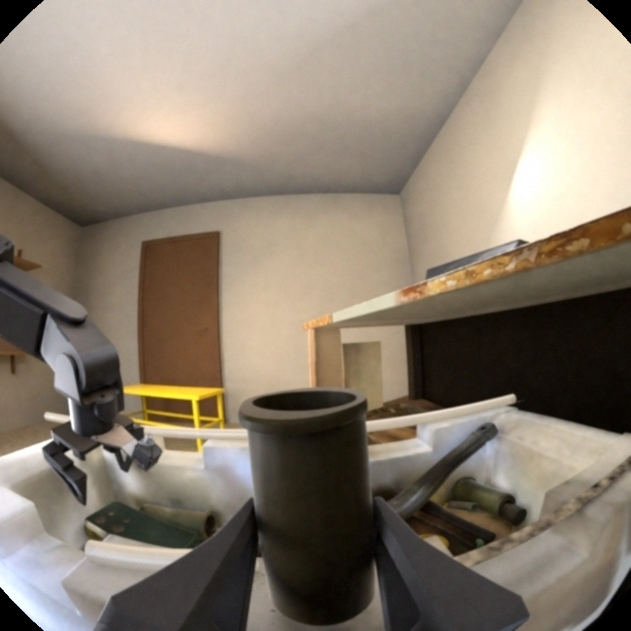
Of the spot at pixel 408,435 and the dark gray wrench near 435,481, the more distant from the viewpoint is the spot at pixel 408,435.
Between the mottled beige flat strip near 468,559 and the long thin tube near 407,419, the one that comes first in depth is the mottled beige flat strip.
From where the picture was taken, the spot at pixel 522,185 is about 121.1cm away.
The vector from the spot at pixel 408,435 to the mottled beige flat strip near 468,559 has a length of 63.1cm.
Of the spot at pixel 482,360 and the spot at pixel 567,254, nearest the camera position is the spot at pixel 567,254.
